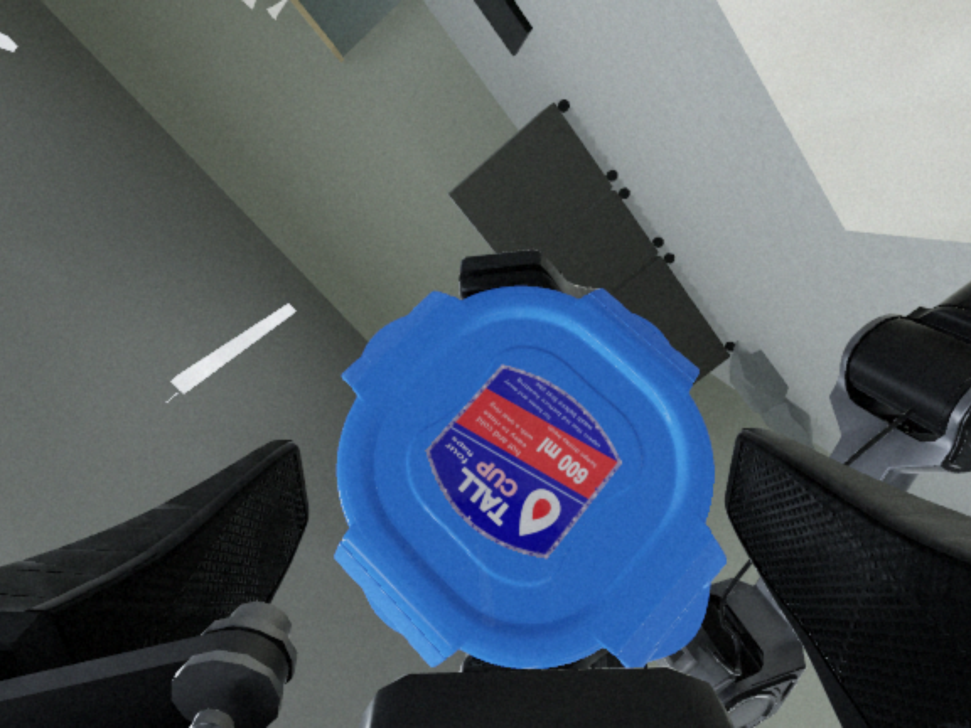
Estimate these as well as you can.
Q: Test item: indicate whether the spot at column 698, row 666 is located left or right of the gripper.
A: Right, I think.
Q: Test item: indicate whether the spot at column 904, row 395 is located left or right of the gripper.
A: Right, I think.
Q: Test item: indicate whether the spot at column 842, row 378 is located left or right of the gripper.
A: Right, I think.
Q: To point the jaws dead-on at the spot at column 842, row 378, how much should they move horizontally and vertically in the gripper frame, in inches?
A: It's 10.3 inches right and 3.7 inches down in the gripper's frame.
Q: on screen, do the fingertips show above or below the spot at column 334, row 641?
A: In the photo, the fingertips are above the spot at column 334, row 641.
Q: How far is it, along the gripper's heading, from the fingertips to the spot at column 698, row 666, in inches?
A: About 7.7 inches along the axis.
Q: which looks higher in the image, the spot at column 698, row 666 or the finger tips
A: The finger tips are higher in the image.
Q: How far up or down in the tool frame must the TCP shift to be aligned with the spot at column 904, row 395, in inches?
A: For the arm to point straight at the spot at column 904, row 395, its up/down shift in the gripper frame is 3.3 inches down.
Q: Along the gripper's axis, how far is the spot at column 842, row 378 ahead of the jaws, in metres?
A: The spot at column 842, row 378: 0.271 metres.
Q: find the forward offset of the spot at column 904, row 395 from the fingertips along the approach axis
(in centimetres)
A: 22.4 centimetres forward.
